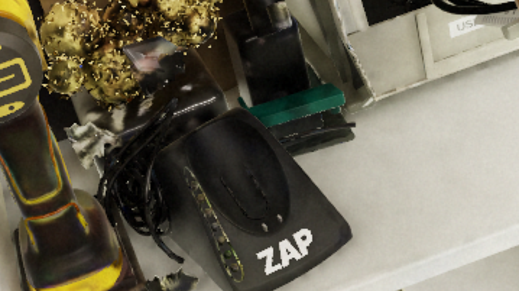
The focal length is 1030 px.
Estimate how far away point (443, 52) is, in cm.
68.6
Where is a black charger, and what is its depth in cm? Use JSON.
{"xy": [279, 233], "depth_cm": 62.8}
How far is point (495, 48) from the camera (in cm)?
68.9
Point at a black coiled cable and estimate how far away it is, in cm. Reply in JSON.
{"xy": [482, 12], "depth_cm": 54.3}
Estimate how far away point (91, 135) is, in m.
0.669
